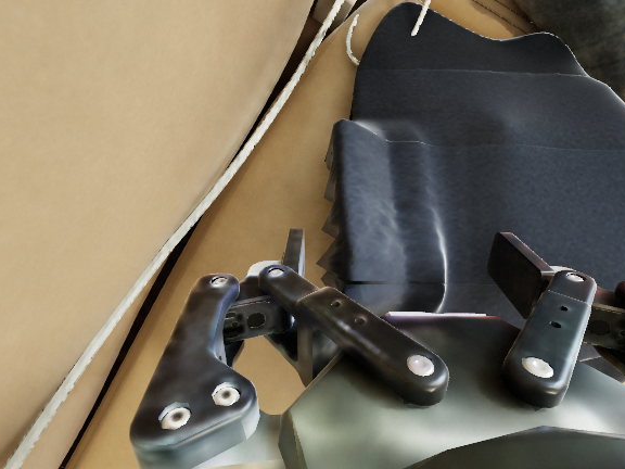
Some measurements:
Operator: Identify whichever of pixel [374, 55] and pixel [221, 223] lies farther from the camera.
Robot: Probably pixel [221, 223].
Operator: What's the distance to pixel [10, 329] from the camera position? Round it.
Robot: About 4 inches from the camera.
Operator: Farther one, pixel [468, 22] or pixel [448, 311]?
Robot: The more distant is pixel [468, 22].
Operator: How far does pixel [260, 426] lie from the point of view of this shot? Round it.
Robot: Depth: 3 inches.
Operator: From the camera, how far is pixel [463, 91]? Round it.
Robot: That's 8 inches.
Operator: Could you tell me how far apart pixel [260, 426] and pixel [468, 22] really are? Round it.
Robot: Roughly 13 inches.
